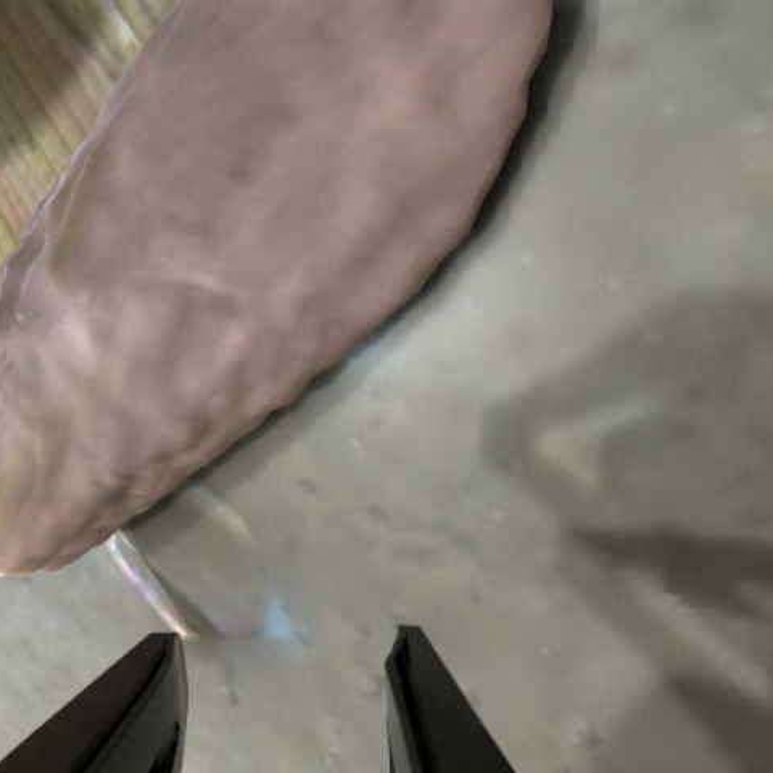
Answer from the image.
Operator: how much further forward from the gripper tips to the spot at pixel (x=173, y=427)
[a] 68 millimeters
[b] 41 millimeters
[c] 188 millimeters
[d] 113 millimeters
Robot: [a] 68 millimeters
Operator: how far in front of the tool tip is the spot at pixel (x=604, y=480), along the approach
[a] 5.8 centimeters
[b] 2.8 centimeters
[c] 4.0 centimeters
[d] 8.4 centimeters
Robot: [a] 5.8 centimeters
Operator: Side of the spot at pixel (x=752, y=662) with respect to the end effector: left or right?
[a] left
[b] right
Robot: [b] right
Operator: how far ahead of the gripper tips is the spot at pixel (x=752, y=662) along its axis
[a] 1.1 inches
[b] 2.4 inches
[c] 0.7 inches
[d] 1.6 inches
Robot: [d] 1.6 inches
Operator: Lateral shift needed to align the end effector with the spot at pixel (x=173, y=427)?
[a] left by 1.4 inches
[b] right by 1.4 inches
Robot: [a] left by 1.4 inches
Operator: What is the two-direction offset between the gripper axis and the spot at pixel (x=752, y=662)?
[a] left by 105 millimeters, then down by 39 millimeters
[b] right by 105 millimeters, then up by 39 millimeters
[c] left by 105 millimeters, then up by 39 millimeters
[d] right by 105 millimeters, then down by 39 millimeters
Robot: [d] right by 105 millimeters, then down by 39 millimeters
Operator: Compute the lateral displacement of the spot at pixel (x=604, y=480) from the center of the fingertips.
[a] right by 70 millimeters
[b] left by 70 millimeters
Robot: [a] right by 70 millimeters
